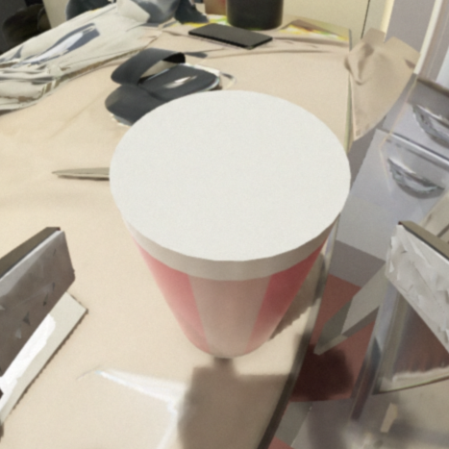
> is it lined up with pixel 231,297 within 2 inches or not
yes
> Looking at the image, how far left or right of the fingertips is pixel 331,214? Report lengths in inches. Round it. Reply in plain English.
The sideways correction needed to align the end effector with pixel 331,214 is 1 inch to the right.
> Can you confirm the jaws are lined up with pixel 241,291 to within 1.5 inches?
yes
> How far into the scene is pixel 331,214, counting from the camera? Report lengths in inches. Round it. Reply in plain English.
Looking through the camera, pixel 331,214 is about 3 inches away.
